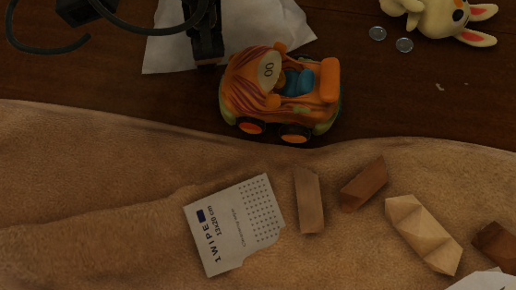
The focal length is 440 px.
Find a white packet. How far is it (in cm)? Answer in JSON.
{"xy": [252, 223], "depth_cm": 38.1}
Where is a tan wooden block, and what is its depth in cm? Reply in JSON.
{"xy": [307, 214], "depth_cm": 37.9}
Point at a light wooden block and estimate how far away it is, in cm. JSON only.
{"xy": [437, 244], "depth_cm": 36.9}
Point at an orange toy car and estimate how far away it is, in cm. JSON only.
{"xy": [276, 77], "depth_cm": 40.3}
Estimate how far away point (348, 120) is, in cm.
45.6
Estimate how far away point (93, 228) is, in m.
0.37
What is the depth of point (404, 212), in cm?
38.5
